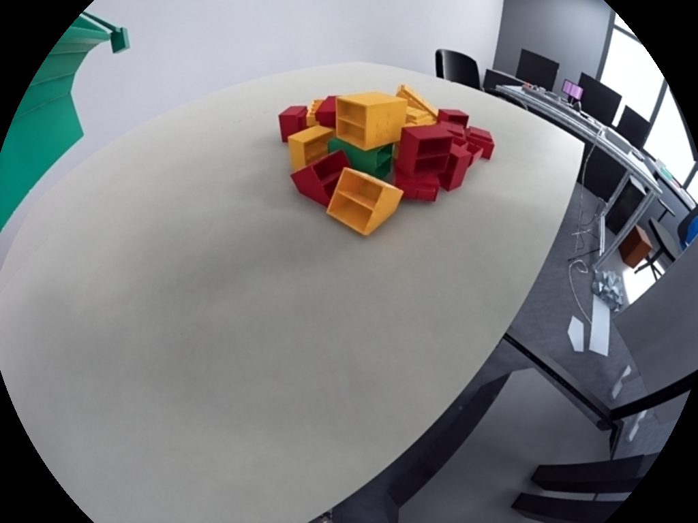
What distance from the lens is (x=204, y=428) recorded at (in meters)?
0.082

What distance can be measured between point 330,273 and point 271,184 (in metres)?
0.101

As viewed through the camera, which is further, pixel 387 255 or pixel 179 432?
pixel 387 255

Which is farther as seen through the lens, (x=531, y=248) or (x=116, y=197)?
(x=116, y=197)

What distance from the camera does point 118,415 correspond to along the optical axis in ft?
0.247

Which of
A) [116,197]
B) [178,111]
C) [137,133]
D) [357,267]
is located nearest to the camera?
[357,267]

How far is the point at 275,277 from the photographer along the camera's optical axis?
0.133 meters

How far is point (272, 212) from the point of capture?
0.167 metres

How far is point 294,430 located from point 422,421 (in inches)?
2.10

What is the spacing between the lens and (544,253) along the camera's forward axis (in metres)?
0.146

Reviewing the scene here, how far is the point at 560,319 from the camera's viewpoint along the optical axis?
0.910 m

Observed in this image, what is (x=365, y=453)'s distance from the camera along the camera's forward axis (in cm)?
8.0

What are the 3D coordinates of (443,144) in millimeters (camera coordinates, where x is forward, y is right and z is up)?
(158, 68, 84)

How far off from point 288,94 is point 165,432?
49.3 cm

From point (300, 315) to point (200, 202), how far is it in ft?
0.448

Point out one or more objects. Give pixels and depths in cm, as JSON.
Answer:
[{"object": "floor paper", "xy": [598, 345], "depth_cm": 78.9}, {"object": "yellow block", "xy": [380, 122], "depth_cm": 14.6}, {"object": "red block", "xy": [433, 143], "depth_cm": 16.7}, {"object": "long grey table", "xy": [592, 128], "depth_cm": 78.1}]

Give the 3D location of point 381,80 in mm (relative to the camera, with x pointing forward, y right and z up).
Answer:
(468, 74, 414)

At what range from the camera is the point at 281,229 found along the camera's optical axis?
0.156 meters
